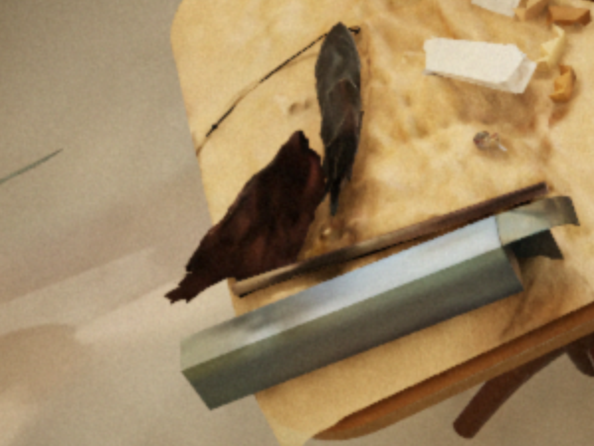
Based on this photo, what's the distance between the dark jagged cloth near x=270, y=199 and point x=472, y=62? approximately 0.33 meters
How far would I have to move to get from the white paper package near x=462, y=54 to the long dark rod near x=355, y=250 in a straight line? approximately 0.32 meters
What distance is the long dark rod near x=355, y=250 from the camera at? approximately 2.19 meters
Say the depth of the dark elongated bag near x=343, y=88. approximately 2.31 meters
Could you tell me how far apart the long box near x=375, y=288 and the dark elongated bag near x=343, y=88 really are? approximately 0.37 meters
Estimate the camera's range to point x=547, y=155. approximately 2.18 meters
